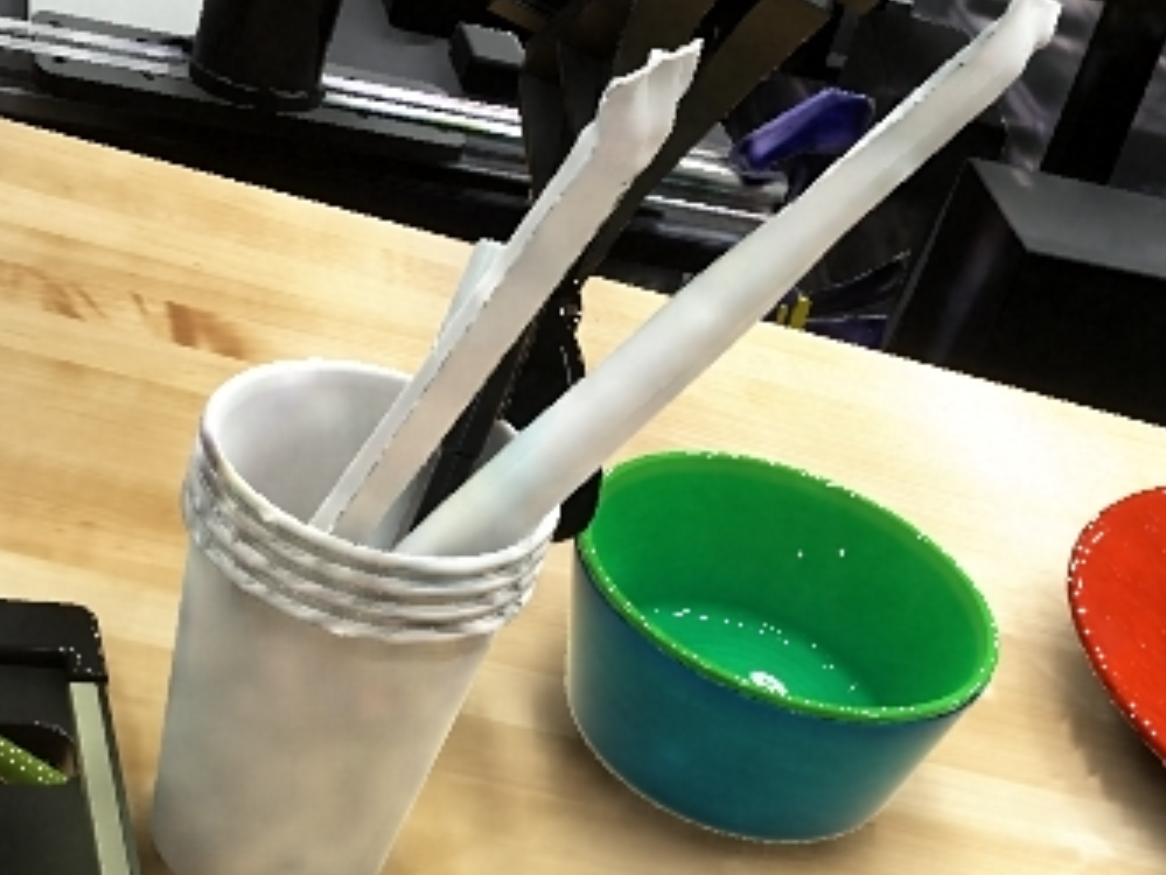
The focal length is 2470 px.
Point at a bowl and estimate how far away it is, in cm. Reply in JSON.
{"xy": [716, 610], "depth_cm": 71.3}
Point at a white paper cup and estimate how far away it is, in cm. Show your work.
Location: (320, 719)
Edge pixels: (182, 595), (468, 690)
Apparent size = √((468 - 182)² + (690 - 595)²) = 301 px
Real size ≈ 6.5 cm
Depth = focal length × real size / apparent size = 2470 × 6.5 / 301 = 53.3 cm
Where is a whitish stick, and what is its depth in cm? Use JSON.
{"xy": [407, 432], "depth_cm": 48.1}
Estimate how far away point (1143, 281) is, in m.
2.550
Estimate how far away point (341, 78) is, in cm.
119.0
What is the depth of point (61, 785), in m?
0.559
